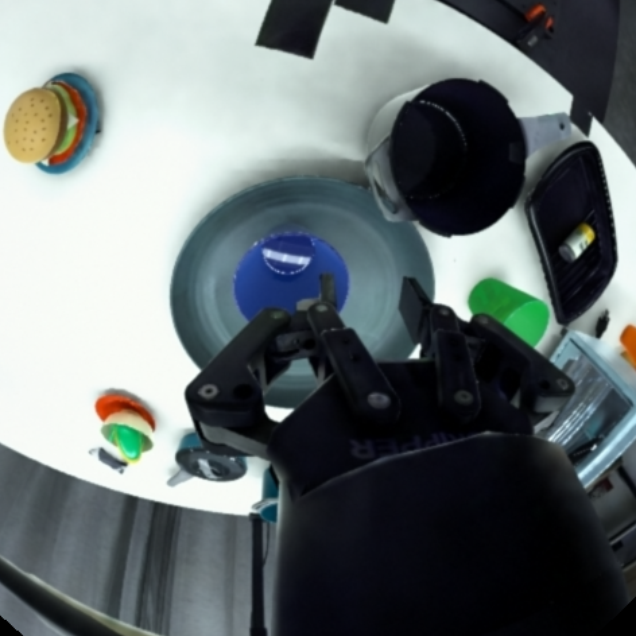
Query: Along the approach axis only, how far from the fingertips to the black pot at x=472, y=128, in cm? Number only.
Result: 11.2
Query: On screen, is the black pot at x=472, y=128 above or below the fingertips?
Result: above
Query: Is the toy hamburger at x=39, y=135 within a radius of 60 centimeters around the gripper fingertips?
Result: yes
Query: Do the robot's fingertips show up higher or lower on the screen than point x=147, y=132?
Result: lower
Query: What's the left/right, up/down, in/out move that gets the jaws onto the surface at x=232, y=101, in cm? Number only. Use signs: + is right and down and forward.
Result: [-9.9, -12.0, 10.6]
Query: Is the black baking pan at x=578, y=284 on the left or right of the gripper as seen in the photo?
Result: right
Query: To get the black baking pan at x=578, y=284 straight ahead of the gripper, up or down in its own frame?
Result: down
